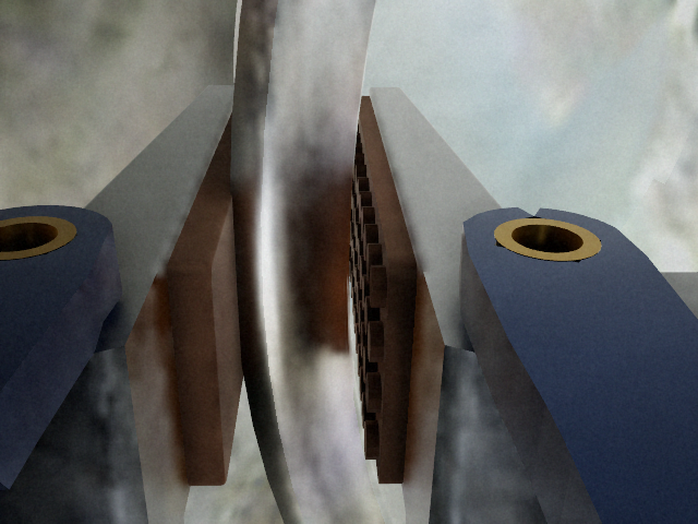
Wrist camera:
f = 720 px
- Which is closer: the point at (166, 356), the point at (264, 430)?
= point at (166, 356)
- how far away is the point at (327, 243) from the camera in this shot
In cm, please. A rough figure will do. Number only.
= 7
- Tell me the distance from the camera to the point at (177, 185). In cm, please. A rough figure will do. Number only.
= 6
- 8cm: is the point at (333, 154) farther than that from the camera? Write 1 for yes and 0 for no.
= 0
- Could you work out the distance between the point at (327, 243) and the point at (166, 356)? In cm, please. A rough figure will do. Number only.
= 2
